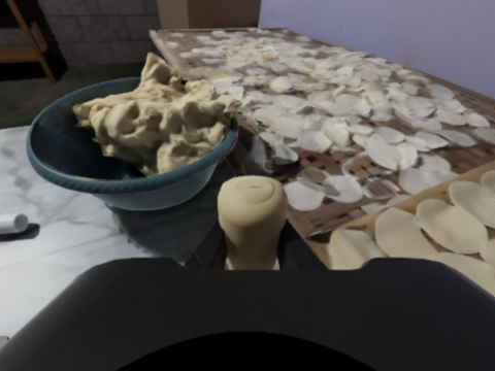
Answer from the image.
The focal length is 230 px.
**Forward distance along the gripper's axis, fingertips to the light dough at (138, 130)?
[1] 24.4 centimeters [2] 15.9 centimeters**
2

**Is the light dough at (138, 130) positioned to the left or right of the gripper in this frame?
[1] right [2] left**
2

